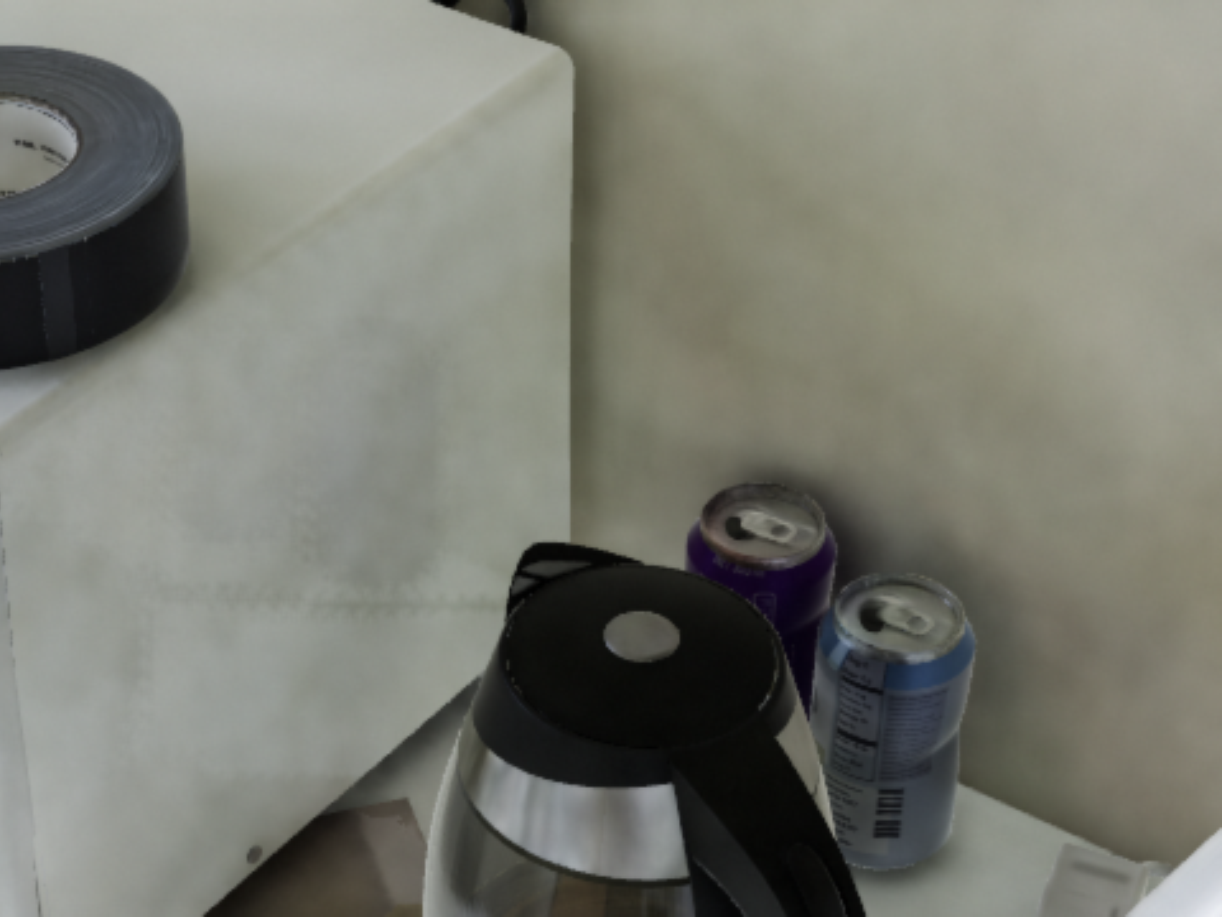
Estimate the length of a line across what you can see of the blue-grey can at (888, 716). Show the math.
True span ≈ 12.9 cm
Edges: (875, 868), (902, 573)
Span in the image = √((902 - 875)² + (868 - 573)²) = 296 px
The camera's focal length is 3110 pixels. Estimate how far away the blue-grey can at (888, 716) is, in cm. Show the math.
Distance = focal length · true span / span in the image = 3110 · 12.9 / 296 = 135.5 cm
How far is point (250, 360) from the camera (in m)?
1.185
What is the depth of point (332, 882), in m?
1.343
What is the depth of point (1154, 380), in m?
1.232
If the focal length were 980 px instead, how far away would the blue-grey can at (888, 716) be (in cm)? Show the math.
Distance = focal length · true span / span in the image = 980 · 12.9 / 296 = 42.7 cm
